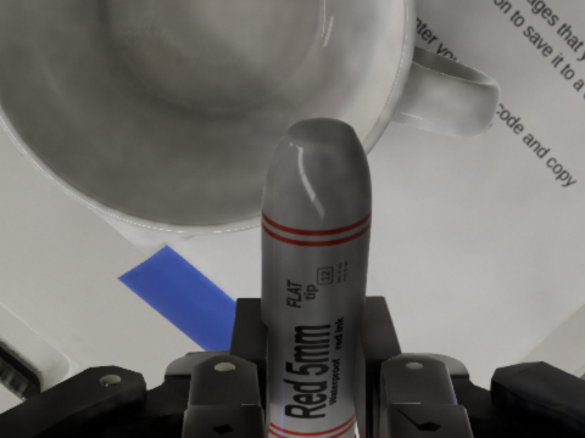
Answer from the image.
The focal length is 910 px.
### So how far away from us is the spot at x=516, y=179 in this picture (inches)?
13.6 in

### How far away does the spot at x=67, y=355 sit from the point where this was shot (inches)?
14.4 in

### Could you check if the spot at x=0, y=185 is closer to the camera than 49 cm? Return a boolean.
true

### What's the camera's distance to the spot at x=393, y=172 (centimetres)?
34.4 cm

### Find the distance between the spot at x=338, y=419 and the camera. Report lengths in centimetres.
19.8 cm

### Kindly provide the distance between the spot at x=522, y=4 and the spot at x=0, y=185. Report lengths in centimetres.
20.5 cm

